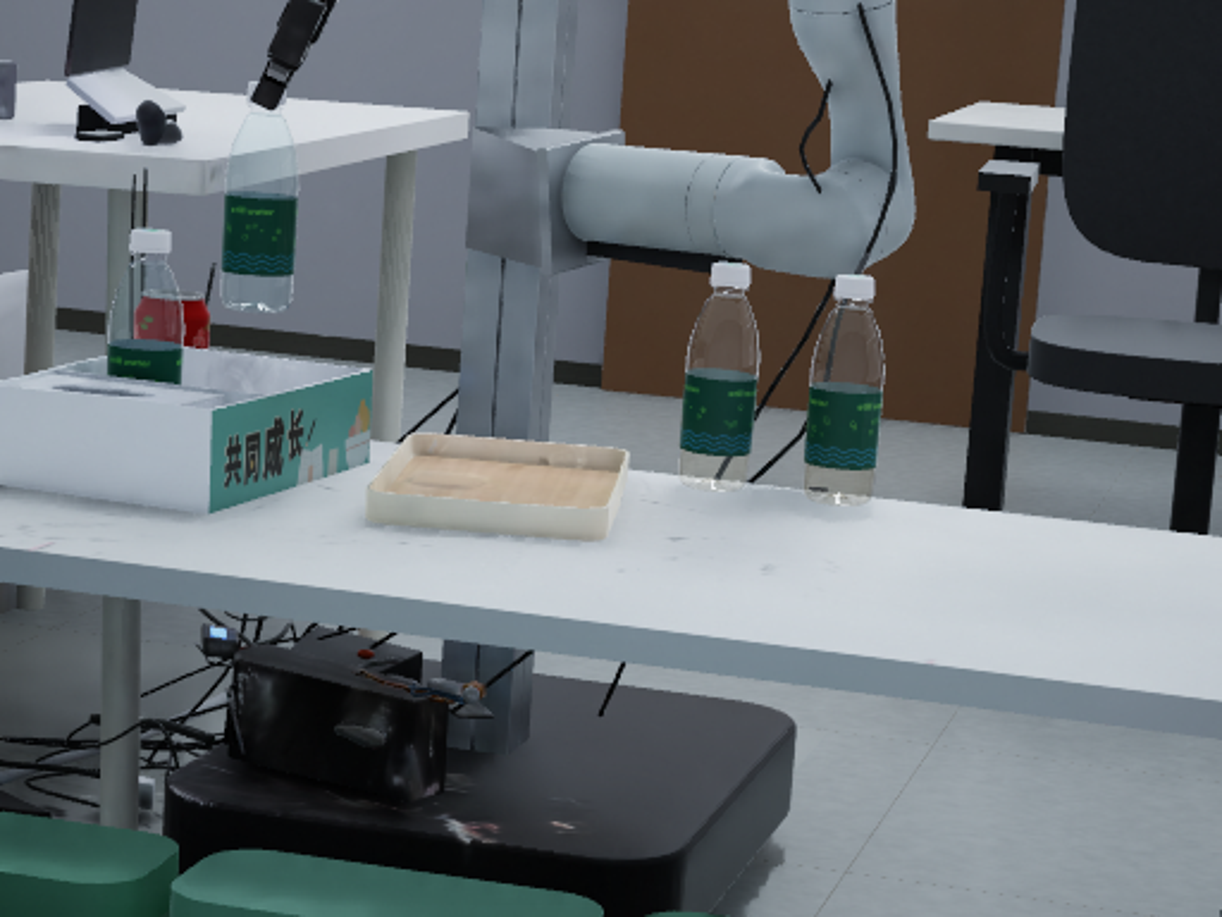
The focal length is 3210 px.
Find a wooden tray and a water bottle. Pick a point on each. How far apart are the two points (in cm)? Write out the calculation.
Wooden tray: at (590, 478), depth ≈ 266.4 cm
Water bottle: at (824, 481), depth ≈ 263.6 cm
Offset across the image ≈ 19.2 cm
Depth offset = 266.4 - 263.6 = 2.8 cm
Distance = √(offset across the image² + depth offset²) = √(19.2² + 2.8²) = 19.4 cm
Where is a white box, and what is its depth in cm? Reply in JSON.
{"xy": [165, 462], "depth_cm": 242.5}
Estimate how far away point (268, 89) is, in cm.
261.6
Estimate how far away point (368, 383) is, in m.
2.676
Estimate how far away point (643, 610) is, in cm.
219.8
